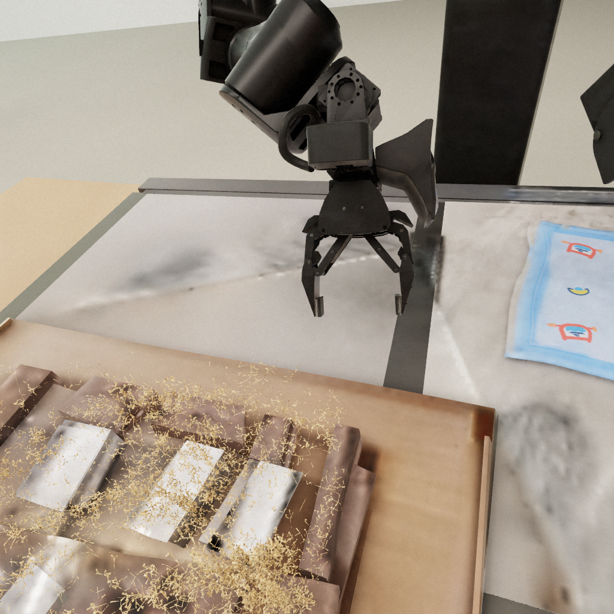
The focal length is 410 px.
1. Is the spot at (333, 28) farther from the camera than the spot at (424, 302), or is it the other way around?
The spot at (424, 302)
2. In three-dimensional space, how far apart are the spot at (178, 558) and the spot at (318, 507)?
12.2 cm
3. From this vantage point, how far off is the spot at (438, 487)?
35.5 cm
4. Checking: how far is the spot at (318, 507) from my camera right now?
32.9 cm
5. How far off is the spot at (324, 166) from whoever took this picture?
34.0 cm
